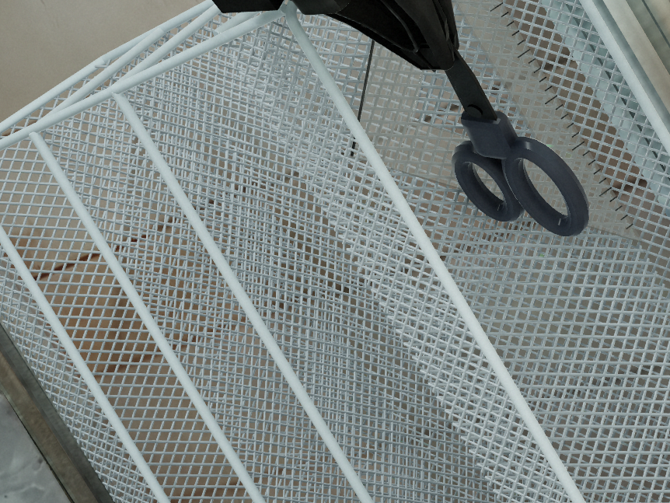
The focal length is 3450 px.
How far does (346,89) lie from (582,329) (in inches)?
6.49

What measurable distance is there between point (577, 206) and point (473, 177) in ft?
0.142

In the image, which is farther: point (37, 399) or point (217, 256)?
point (37, 399)

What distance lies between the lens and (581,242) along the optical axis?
1381 millimetres

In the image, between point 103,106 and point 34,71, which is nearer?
point 103,106

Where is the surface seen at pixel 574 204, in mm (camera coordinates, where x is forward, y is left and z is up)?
(1216, -84, 17)

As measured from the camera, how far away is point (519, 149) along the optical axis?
3.954 ft

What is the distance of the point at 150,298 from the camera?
134.5 centimetres

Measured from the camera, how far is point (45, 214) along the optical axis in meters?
1.613

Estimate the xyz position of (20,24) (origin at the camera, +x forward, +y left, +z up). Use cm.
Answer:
(155.5, 14.2, 10.2)

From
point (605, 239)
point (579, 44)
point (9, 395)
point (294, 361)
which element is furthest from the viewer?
point (9, 395)

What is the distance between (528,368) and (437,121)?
109mm

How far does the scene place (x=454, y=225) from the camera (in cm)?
142.8

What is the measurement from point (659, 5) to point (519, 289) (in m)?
0.191

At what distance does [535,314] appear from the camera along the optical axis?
4.657 ft

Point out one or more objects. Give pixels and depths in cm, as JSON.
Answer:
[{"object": "white wire rack", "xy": [145, 69], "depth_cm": 125.2}, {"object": "scissors", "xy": [497, 143], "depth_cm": 120.7}]

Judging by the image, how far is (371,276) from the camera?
121.9 cm

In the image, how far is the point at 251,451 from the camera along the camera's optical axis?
135.8 centimetres
